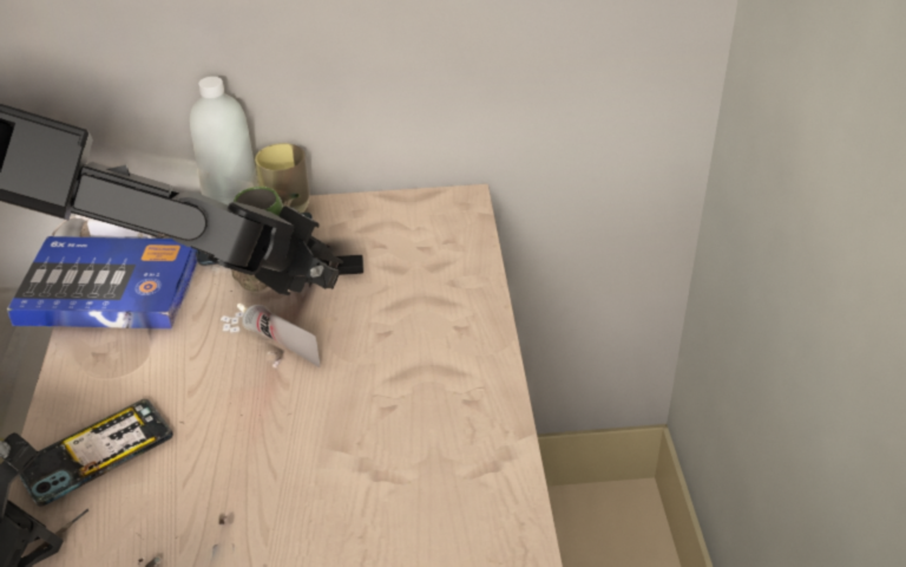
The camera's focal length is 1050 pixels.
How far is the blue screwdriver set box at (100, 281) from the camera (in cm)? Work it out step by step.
Real size ~ 22.1 cm
Opposite edges: (22, 280), (188, 284)
Size in pixels = sqrt((188 - 22)**2 + (284 - 280)**2) = 166 px
Distance = focal length * real size / size in pixels = 1050 * 22.1 / 166 = 139.8 cm
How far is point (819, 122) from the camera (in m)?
1.200
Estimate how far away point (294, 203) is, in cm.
151.2
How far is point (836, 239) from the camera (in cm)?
117.4
